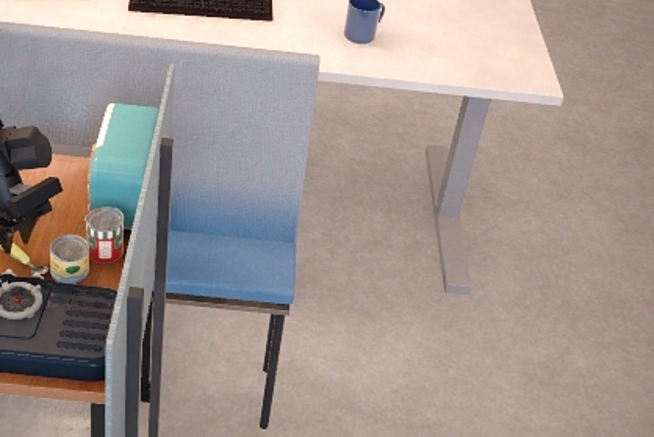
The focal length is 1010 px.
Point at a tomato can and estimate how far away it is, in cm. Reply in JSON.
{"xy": [104, 218], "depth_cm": 179.5}
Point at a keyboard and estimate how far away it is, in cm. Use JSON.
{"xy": [235, 0], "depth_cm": 253.6}
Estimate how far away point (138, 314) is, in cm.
148.7
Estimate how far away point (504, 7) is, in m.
2.694
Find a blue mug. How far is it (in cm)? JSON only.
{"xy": [368, 7], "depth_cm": 247.9}
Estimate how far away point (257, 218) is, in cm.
217.9
